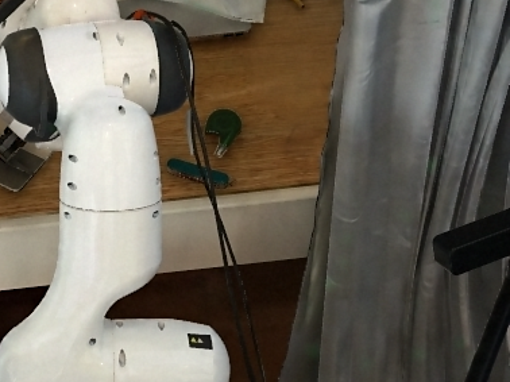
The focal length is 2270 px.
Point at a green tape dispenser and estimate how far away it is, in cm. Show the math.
Pixel: (221, 122)
Edges: (207, 118), (234, 141)
Apparent size = sqrt((234 - 207)**2 + (141 - 118)**2) = 35 px
Real size ~ 5.3 cm
Depth = focal length * real size / apparent size = 2270 * 5.3 / 35 = 343.7 cm
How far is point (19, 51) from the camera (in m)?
2.44
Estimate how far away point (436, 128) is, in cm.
273.8
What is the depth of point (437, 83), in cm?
266.4
